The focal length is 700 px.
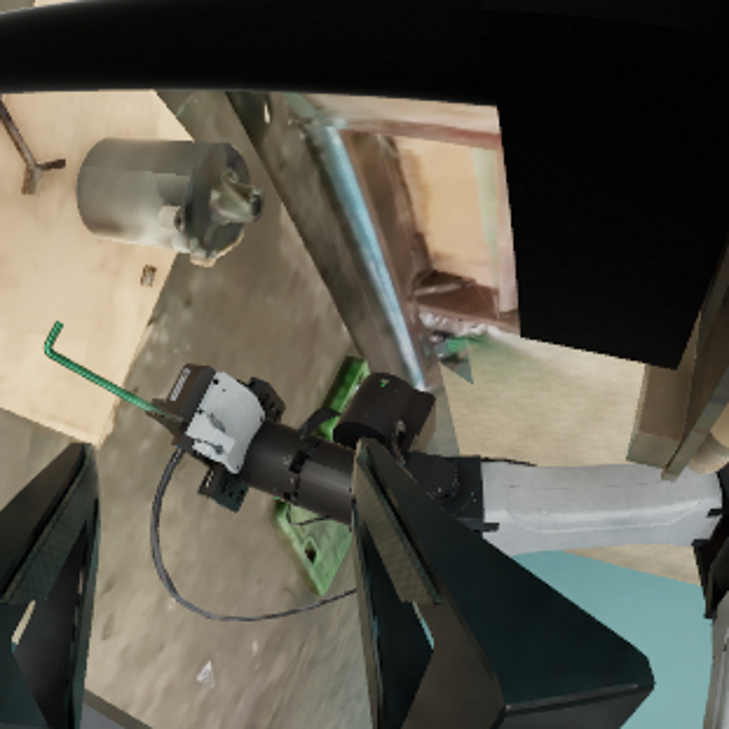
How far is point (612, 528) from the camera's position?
0.479 m

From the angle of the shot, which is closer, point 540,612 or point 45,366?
point 540,612

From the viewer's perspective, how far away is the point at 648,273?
23.0 centimetres

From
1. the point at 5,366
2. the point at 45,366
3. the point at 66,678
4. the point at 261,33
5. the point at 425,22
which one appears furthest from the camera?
the point at 45,366

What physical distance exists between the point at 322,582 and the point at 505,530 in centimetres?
120.6

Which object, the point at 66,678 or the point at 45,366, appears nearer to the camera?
the point at 66,678

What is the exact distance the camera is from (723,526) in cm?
51.5

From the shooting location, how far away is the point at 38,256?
62.3 centimetres

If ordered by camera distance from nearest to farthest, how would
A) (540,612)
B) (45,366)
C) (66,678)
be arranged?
(540,612), (66,678), (45,366)

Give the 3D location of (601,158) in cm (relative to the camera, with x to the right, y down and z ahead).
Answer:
(6.9, -5.7, 18.8)

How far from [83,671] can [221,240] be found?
0.585 metres

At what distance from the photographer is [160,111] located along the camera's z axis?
743 millimetres

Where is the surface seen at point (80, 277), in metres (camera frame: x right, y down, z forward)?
(-0.294, -0.090, 0.687)

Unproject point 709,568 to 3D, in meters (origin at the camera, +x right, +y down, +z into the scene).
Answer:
(0.271, 0.157, 0.490)

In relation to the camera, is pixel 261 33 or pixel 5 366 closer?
pixel 261 33

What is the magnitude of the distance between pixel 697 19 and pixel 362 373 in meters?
1.339

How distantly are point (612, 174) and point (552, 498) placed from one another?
1.098 feet

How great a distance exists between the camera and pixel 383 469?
128 millimetres

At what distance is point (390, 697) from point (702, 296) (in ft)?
0.586

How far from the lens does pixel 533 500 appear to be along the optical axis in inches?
19.07

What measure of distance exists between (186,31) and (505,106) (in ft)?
0.554

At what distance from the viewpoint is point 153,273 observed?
783mm

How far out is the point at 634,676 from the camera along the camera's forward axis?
75 mm
